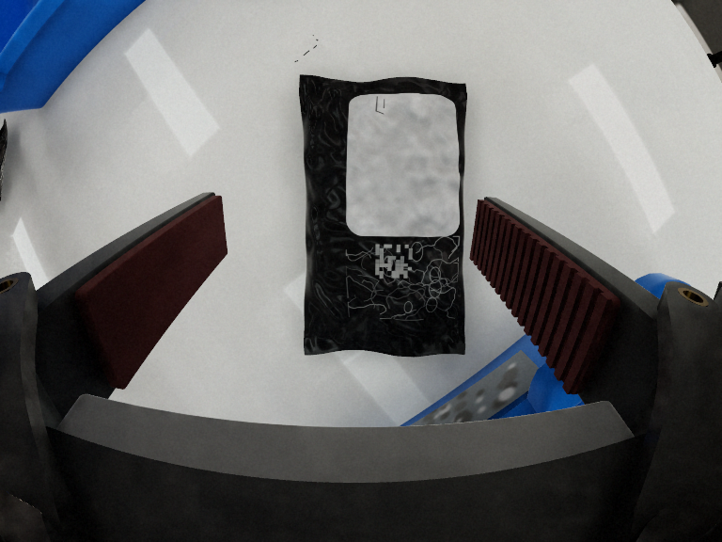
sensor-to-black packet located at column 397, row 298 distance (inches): 6.0
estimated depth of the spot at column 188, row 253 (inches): 3.3
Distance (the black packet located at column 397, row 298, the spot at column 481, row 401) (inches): 2.4
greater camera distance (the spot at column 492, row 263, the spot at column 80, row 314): spot at column 492, row 263
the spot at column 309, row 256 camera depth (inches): 6.2
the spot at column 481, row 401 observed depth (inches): 5.5
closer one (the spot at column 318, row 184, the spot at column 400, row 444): spot at column 400, row 444
